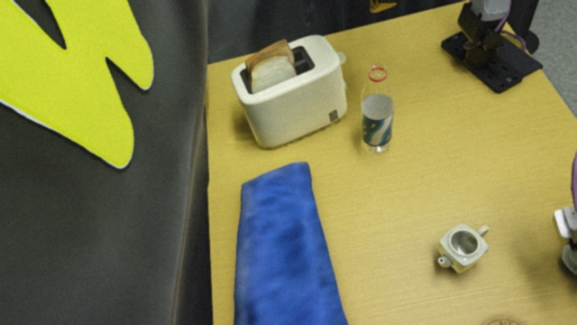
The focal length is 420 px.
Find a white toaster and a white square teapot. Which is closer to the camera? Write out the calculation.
White toaster: at (317, 100), depth ~ 87.7 cm
White square teapot: at (460, 241), depth ~ 74.6 cm
Compare the depths: 74.6 < 87.7
Closer to the camera: white square teapot
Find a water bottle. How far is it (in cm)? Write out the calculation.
Pixel: (378, 83)
Endpoints: (360, 109), (393, 109)
Apparent span = 393 - 360 = 33 px
Real span ~ 6.1 cm
Distance = focal length * real span / apparent span = 420 * 6.1 / 33 = 77.6 cm
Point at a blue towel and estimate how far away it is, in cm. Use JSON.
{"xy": [291, 239], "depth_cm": 79.5}
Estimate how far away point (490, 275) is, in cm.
71.5
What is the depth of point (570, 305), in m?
0.667
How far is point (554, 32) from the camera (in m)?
1.915
